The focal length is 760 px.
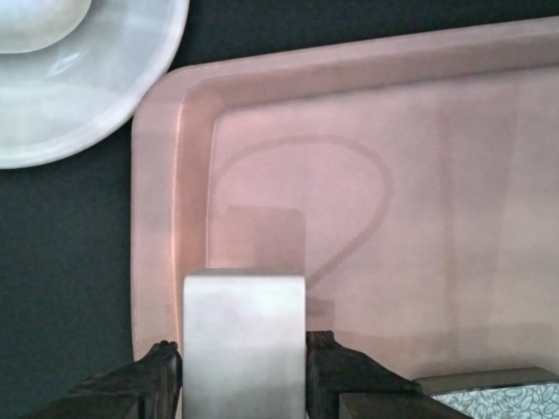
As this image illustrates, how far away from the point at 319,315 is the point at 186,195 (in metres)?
0.048

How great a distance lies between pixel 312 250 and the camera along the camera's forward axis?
20.7cm

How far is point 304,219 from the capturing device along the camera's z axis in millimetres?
208

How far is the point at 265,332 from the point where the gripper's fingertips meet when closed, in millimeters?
10

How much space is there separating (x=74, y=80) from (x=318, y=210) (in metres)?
0.075

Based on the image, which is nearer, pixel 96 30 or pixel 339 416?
pixel 339 416

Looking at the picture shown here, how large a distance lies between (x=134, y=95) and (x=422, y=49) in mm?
77

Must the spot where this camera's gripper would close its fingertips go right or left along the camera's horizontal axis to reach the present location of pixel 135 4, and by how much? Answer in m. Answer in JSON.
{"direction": "left", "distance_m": 0.033}

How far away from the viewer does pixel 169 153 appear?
0.198 meters

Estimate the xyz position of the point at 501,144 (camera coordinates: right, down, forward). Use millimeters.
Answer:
(61, -18, 210)

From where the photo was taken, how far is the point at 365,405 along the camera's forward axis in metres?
0.101

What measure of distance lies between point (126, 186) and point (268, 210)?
0.131ft

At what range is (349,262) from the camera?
0.680 feet

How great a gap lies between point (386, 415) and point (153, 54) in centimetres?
13.4

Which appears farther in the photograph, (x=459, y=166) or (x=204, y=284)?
(x=459, y=166)

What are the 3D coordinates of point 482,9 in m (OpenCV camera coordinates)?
(0.057, -0.056, 0.215)

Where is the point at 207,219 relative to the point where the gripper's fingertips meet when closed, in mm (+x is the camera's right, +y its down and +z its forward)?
(-14, -23, 68)

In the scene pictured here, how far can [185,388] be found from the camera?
13.0 cm

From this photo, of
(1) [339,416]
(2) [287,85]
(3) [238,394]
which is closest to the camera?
(1) [339,416]

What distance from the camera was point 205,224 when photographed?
20.7cm

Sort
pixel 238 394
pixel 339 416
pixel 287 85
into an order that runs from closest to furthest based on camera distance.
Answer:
pixel 339 416 < pixel 238 394 < pixel 287 85

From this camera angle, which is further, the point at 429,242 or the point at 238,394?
the point at 429,242

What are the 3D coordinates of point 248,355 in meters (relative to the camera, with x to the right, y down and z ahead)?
(-0.005, 0.025, 0.130)

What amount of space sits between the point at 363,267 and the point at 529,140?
0.058 metres

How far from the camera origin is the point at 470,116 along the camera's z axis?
0.210 metres

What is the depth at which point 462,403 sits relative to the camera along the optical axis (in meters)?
0.184

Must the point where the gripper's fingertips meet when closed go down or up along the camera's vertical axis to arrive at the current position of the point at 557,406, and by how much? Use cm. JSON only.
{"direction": "down", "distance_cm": 2.2}
